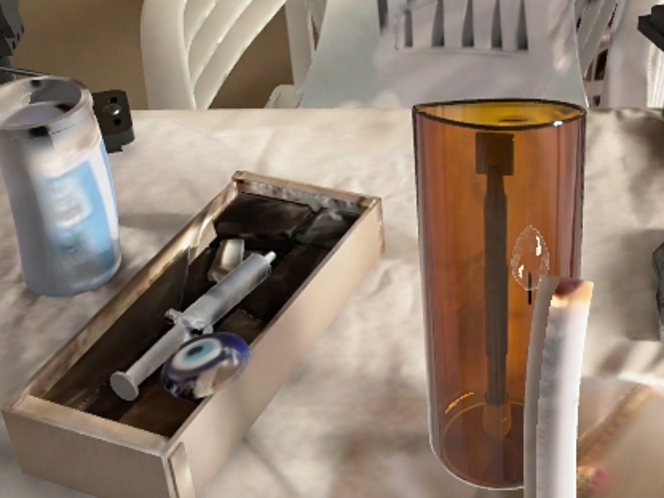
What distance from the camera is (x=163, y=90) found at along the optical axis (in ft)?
3.94

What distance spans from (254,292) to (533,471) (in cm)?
22.8

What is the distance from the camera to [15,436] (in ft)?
1.78

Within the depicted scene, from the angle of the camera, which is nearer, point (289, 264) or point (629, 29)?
point (289, 264)

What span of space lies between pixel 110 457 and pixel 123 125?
345mm

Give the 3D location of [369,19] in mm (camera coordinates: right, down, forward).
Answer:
(47, -285, 1415)

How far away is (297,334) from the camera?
59.3 centimetres

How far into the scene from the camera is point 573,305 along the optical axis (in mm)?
367

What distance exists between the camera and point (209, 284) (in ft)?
2.04

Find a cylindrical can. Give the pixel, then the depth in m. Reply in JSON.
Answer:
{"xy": [56, 165], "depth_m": 0.627}

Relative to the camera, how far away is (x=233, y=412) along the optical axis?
1.797 ft

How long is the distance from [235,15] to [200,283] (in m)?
0.74

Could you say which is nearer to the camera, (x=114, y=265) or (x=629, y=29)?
(x=114, y=265)

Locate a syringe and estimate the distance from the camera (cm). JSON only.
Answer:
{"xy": [248, 276], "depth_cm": 60.2}

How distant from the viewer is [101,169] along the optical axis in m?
0.65

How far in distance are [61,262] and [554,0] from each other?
84.5 centimetres

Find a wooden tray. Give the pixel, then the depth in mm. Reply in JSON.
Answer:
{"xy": [102, 450], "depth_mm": 516}

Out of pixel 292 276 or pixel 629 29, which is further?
pixel 629 29

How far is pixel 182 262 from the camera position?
2.074ft

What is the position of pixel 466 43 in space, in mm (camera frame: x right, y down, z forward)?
(167, -253, 1395)
